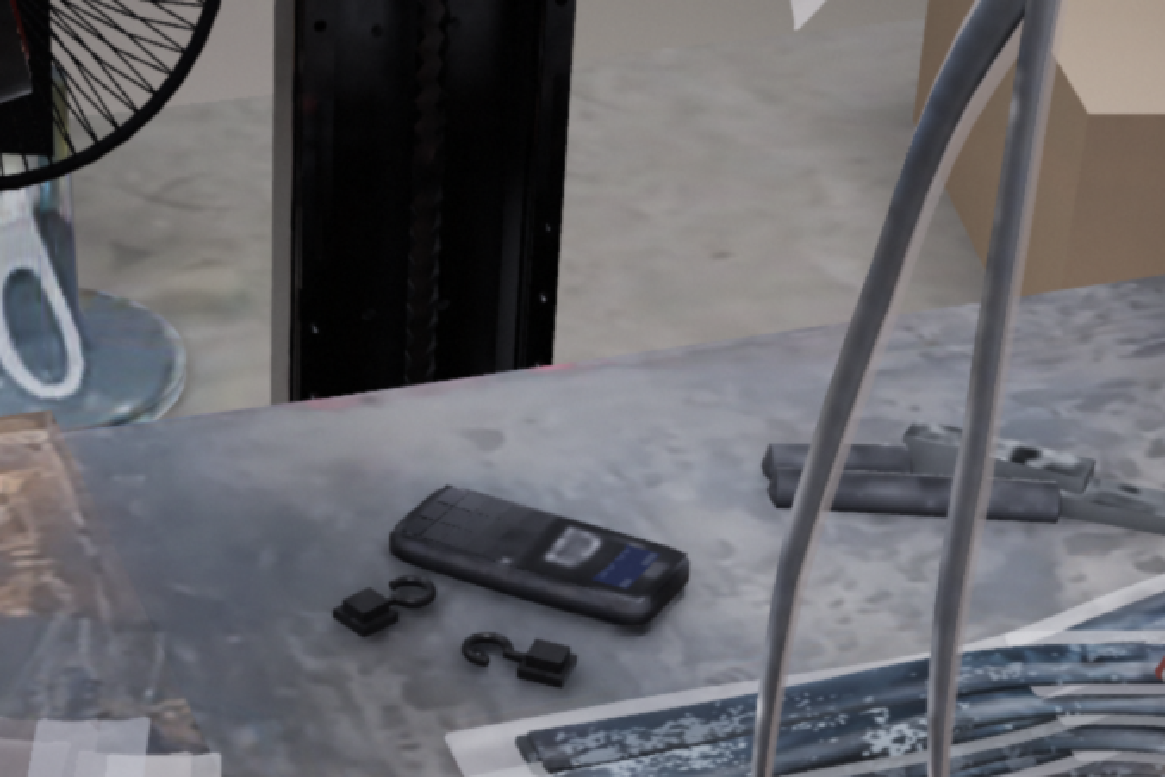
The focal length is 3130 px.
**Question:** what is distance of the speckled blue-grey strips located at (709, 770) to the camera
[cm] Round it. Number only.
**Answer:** 111

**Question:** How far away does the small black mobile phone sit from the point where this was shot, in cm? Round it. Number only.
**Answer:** 125

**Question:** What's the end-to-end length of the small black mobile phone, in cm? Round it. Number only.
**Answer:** 11

